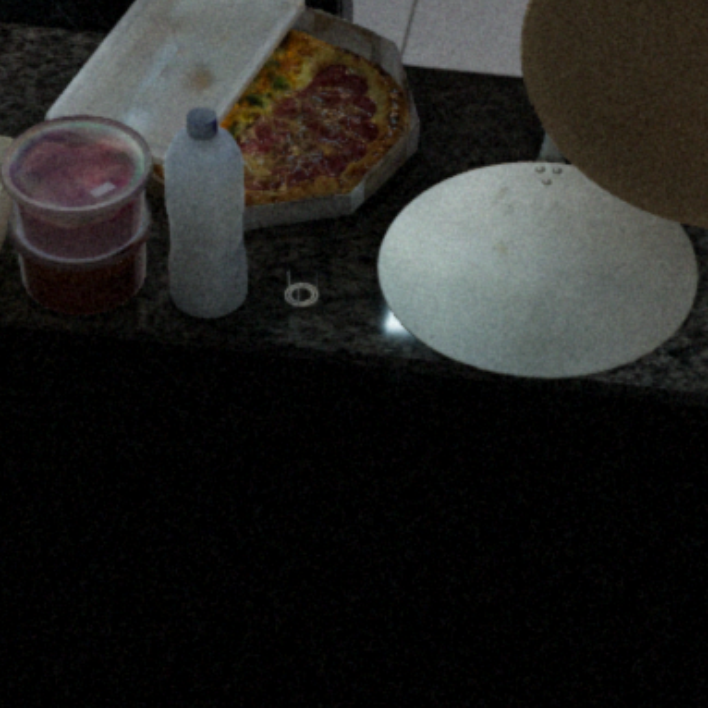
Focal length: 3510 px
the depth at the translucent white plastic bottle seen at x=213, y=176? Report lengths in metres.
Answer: 3.59 m
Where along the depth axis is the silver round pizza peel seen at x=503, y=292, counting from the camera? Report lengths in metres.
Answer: 3.74 m
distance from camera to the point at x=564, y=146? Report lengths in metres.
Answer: 3.44 m
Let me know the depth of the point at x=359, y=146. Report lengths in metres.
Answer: 3.91 m
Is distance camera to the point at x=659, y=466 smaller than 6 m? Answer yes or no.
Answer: yes
